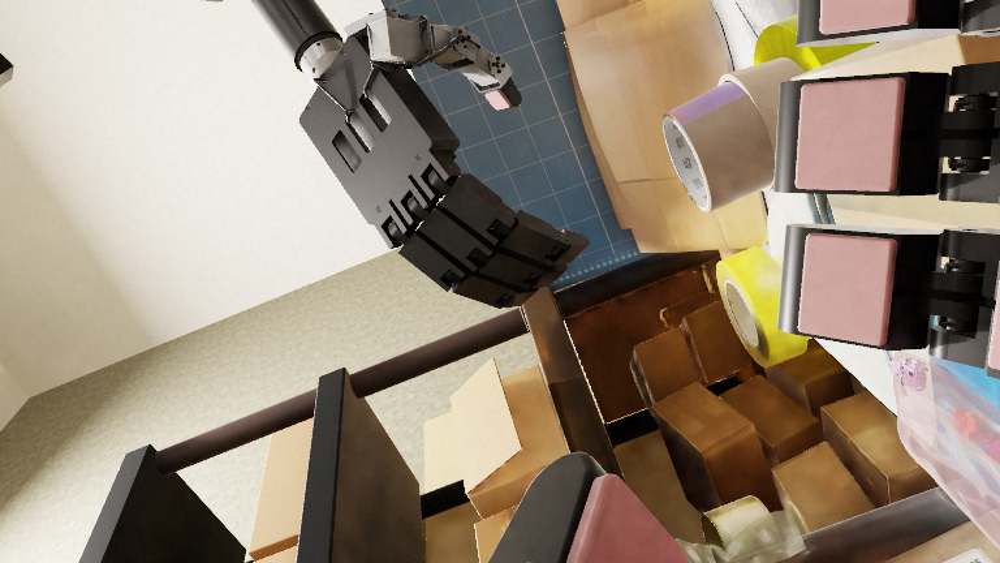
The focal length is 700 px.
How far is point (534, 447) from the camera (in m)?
0.723
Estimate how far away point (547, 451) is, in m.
0.713
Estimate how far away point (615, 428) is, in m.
1.112
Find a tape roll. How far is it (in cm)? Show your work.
Location: (720, 130)
Opposite edges: (697, 96), (742, 197)
Apparent size = √((742 - 697)² + (197 - 96)²) = 111 px
Physical size ≈ 8.2 cm
Distance = focal length · physical size / apparent size = 700 · 8.2 / 111 = 51.7 cm
